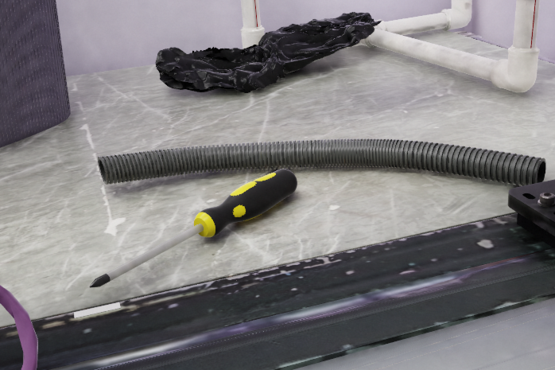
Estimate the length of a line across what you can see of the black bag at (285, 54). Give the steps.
Real size ≈ 28.2 cm
Edge pixels: (160, 79), (360, 40)
Size in the image = √((360 − 160)² + (79 − 40)²) = 204 px
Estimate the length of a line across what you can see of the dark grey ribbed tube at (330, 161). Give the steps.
Real size ≈ 37.7 cm
Edge pixels: (97, 160), (546, 162)
Size in the image = √((546 − 97)² + (162 − 160)²) = 449 px
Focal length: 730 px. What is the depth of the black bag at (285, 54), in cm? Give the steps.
Distance from the camera = focal length × real size ÷ size in the image = 730 × 28.2 ÷ 204 = 100.9 cm
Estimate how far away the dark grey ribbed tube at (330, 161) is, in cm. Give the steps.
Distance from the camera = focal length × real size ÷ size in the image = 730 × 37.7 ÷ 449 = 61.3 cm
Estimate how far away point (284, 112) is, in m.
0.85
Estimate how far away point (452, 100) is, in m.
0.85
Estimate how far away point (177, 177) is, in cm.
68.3
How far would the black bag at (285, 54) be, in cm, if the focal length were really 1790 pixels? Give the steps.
Distance from the camera = focal length × real size ÷ size in the image = 1790 × 28.2 ÷ 204 = 247.4 cm
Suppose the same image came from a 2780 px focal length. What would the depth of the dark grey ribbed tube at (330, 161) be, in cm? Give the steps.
Distance from the camera = focal length × real size ÷ size in the image = 2780 × 37.7 ÷ 449 = 233.4 cm
